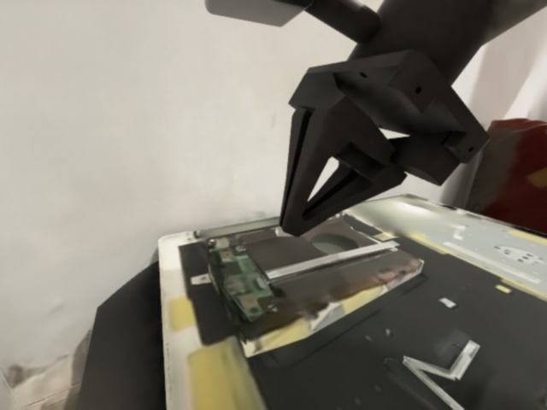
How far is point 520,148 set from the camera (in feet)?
1.26

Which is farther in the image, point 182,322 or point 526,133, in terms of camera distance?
point 526,133

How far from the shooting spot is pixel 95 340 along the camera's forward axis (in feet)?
0.54

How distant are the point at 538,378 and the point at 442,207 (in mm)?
248

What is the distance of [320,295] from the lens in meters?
0.13

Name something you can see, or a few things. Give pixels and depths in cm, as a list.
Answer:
- drive tray (290, 308): 11.7 cm

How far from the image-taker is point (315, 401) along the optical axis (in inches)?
3.44

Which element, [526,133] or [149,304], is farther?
[526,133]

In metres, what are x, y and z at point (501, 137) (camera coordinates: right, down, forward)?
(0.414, -0.122, 0.415)

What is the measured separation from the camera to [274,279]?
13.9 cm

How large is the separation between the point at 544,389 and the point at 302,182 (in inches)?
5.37

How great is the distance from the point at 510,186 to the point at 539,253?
276mm

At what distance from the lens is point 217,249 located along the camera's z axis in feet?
0.55

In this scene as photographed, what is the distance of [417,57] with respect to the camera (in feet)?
0.26

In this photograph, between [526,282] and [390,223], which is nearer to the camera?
[526,282]

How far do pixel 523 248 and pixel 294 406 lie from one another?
25.4cm

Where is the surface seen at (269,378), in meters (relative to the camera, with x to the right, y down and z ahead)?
(-0.002, 0.072, 0.095)

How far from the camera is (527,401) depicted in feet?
0.30
